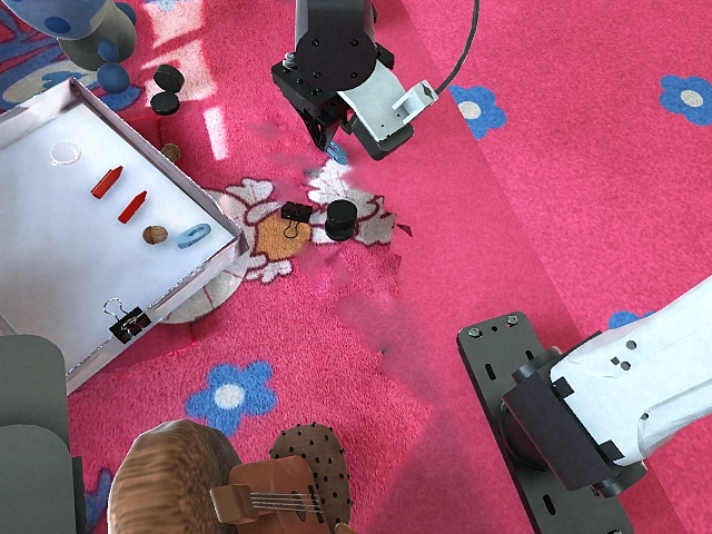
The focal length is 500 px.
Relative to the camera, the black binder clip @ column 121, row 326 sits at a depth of 438 millimetres.
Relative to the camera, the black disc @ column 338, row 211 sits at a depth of 507 millimetres.
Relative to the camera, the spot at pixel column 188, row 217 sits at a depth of 523 millimetres.
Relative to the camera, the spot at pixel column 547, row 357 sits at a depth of 311 millimetres.
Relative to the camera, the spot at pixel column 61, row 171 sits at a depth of 545 millimetres.
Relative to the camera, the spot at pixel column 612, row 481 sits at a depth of 283 millimetres.
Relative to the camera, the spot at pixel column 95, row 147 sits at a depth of 561 millimetres.
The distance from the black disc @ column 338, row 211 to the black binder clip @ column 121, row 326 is 222 millimetres.
